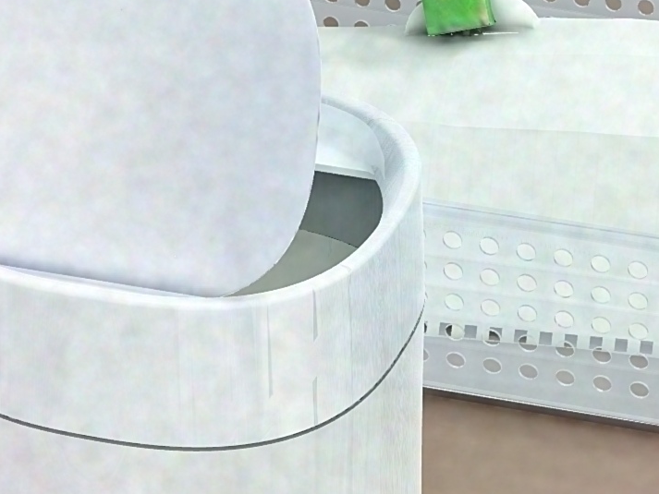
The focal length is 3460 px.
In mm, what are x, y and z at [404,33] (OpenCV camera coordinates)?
(26, -74, 1204)

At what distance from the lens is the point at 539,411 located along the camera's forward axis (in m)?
1.11

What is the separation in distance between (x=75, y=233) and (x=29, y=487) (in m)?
0.08

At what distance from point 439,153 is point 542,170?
0.04 metres

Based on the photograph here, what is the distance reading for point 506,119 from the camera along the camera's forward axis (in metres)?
1.15

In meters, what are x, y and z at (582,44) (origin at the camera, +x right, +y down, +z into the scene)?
(0.086, -0.069, 1.170)

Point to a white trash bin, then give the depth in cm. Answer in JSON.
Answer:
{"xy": [74, 61], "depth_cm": 90.3}

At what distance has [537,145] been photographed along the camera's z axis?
114.6 centimetres

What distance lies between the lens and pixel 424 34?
47.27 inches

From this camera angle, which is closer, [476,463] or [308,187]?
[308,187]

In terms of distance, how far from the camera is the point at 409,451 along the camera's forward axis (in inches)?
39.21

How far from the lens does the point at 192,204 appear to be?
905 millimetres

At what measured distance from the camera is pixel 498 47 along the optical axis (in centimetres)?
117.9

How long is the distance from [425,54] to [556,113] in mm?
60

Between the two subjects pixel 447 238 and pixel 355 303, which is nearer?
pixel 355 303

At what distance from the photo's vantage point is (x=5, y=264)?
928mm

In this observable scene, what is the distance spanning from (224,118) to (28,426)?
0.11 m
